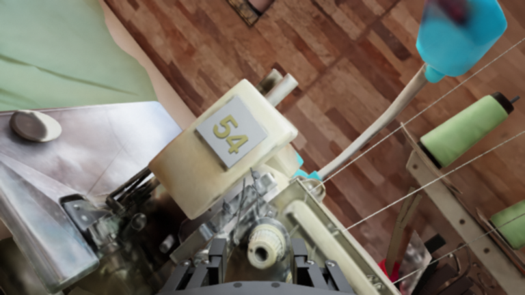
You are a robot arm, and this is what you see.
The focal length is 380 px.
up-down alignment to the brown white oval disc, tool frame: Up by 0.064 meters.
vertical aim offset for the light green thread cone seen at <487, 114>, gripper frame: Up by 0.051 meters.
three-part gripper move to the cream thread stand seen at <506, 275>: Right by 0.312 meters, down by 0.151 meters, forward by 0.246 meters.
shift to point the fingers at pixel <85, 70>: Left by 0.237 meters, up by 0.105 meters.
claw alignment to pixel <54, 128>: Left by 0.151 meters, up by 0.060 meters.
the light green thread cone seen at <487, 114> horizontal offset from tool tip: Right by 0.277 meters.
